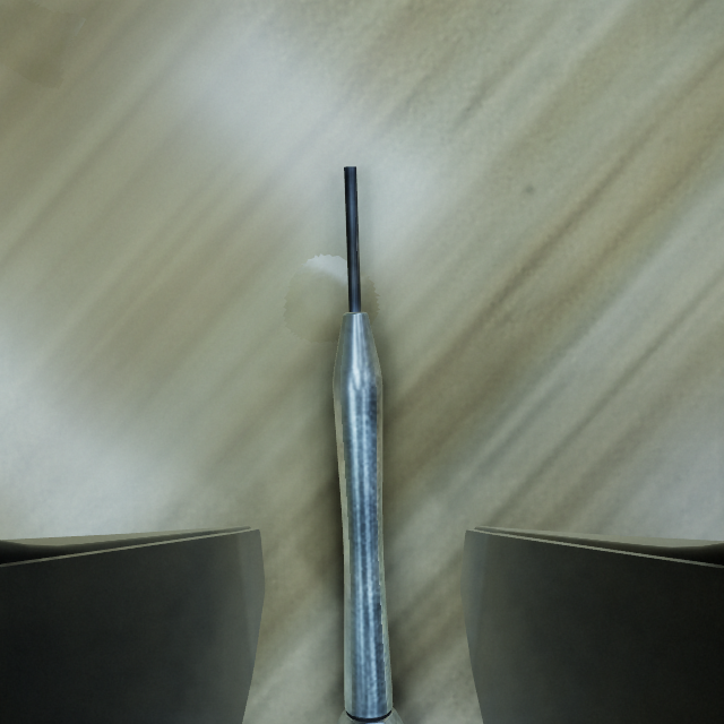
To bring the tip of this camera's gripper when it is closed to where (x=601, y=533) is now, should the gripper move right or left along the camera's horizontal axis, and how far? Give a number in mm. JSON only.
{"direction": "right", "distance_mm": 38}

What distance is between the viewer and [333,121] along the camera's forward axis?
114 mm

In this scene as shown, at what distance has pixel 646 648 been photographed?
41 millimetres

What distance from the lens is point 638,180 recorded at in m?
0.114

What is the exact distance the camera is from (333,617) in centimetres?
11.8

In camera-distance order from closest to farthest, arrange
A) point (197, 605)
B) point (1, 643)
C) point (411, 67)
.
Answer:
point (1, 643)
point (197, 605)
point (411, 67)

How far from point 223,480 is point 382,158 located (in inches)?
2.22

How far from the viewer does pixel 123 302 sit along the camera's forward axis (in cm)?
11.5

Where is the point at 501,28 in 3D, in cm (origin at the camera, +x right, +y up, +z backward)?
(2.2, 5.1, -11.3)

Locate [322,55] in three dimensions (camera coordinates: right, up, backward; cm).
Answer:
(-0.6, 4.7, -11.3)

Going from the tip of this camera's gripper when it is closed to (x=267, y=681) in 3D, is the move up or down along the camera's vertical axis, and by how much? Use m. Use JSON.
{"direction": "down", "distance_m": 0.025}

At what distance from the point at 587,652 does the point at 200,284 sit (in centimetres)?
8.3

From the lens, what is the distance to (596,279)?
0.115m

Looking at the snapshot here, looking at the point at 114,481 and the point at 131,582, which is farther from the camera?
the point at 114,481

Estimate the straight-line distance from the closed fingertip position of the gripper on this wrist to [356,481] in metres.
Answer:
0.012

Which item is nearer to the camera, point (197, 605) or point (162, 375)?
point (197, 605)

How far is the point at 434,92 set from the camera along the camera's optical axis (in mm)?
114

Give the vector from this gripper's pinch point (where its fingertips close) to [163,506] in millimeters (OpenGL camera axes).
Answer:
(-32, 4, -15)

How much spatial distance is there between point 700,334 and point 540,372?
0.085 feet

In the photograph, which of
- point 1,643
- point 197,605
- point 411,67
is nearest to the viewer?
point 1,643

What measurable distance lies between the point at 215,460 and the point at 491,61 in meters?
0.076

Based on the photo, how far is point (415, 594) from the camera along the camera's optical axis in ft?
0.385

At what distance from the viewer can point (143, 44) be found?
0.372ft

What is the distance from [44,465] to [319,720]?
0.060 m

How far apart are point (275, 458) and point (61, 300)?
0.137ft

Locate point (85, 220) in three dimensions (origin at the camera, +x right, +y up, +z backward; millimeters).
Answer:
(-43, 22, -115)
